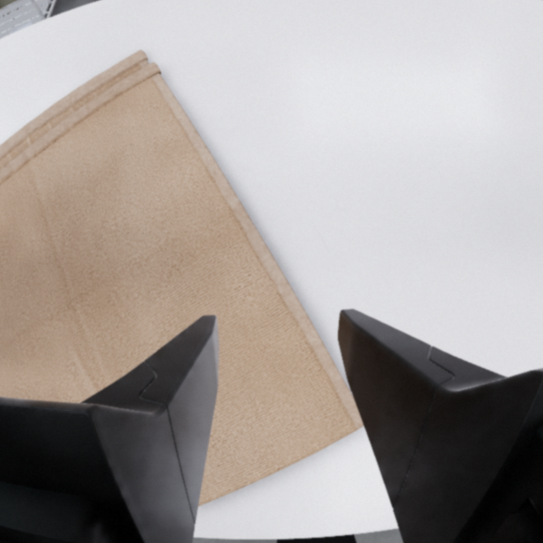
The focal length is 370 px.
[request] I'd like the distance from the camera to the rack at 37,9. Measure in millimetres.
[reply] 1196
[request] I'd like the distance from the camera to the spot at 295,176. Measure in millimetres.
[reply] 300
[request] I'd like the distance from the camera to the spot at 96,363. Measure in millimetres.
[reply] 271
